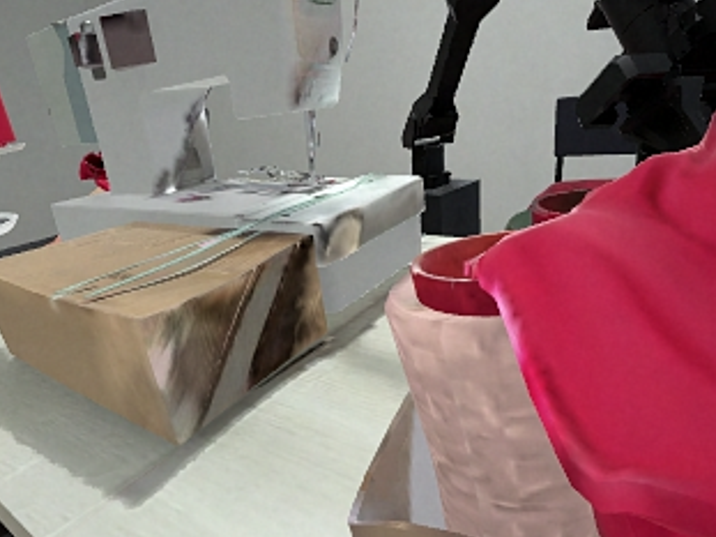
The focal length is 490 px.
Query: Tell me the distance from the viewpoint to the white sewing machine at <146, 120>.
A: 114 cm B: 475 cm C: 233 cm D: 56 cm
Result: D: 56 cm
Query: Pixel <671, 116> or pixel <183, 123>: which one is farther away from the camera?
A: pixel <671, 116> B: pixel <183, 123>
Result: B: pixel <183, 123>
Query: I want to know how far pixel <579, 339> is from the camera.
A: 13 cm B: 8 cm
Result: B: 8 cm
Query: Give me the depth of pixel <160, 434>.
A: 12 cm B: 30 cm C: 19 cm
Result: B: 30 cm
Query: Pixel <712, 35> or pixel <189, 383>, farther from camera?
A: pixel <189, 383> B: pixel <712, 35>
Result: B: pixel <712, 35>
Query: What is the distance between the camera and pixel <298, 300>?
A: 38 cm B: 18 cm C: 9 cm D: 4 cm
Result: A: 38 cm
